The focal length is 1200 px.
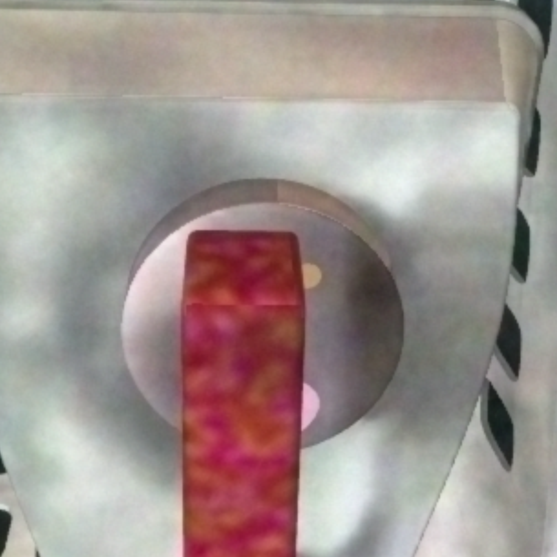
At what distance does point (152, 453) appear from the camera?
158 millimetres

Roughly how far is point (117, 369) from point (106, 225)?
0.066 feet

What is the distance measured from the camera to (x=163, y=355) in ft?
0.464

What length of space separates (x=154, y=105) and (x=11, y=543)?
194 mm

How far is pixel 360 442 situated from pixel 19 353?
1.82 inches

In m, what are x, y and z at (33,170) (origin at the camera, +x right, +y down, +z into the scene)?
(-0.029, -0.013, 0.141)

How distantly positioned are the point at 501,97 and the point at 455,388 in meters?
0.038

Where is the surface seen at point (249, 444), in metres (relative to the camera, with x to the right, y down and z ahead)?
(-0.002, 0.014, 0.100)

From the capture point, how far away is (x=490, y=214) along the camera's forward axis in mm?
145

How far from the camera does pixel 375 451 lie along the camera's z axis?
15.9cm

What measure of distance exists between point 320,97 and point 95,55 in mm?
28

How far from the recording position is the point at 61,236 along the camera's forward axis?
14.5 cm

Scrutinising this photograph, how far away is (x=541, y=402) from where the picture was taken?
25.9cm

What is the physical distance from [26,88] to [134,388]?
41 mm

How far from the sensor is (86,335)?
150mm

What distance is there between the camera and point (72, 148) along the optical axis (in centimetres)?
14.0

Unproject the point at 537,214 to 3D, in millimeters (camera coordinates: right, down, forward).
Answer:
(54, -13, 252)

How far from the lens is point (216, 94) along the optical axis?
0.139 m
